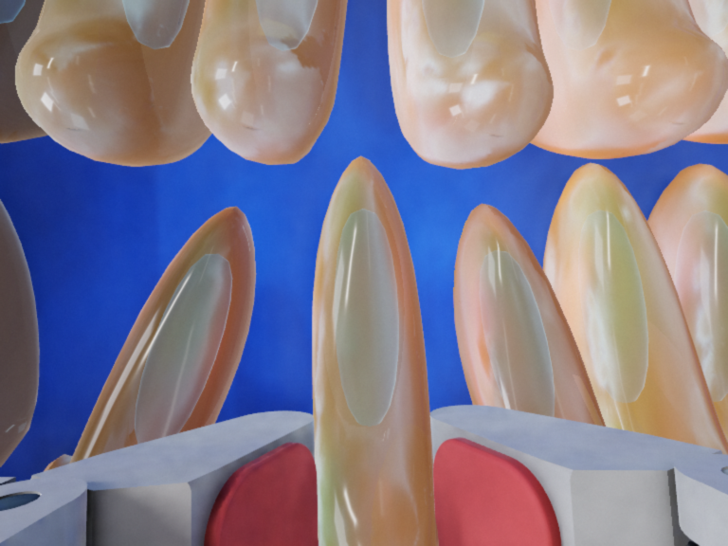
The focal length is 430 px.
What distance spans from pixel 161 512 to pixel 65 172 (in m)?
0.099

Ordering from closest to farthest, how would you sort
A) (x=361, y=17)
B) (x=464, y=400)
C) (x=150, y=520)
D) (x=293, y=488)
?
(x=150, y=520) < (x=293, y=488) < (x=361, y=17) < (x=464, y=400)

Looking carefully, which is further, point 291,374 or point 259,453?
point 291,374

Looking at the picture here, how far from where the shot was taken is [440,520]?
87 millimetres

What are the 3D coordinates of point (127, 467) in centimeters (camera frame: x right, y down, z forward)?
(-3.8, 3.1, 6.9)

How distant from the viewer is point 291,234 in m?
0.127

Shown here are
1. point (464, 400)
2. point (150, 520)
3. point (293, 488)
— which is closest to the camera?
point (150, 520)

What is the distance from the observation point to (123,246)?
124mm

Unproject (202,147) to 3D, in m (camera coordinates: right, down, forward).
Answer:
(-0.045, -0.035, 0.120)

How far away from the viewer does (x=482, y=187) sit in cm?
12.9

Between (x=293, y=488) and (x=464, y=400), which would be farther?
(x=464, y=400)

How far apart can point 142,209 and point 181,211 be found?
0.011 m

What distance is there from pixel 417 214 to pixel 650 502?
0.088 m

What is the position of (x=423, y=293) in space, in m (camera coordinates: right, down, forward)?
(0.018, 0.006, 0.134)

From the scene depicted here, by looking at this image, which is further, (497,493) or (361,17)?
(361,17)

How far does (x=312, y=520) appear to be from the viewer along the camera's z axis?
0.088 metres

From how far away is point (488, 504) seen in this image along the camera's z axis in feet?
0.243

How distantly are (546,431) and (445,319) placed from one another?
0.058 meters

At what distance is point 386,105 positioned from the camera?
0.399 feet

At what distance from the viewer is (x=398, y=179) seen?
126 mm

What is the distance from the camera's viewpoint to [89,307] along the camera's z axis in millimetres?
127

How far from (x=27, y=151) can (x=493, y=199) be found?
0.130m
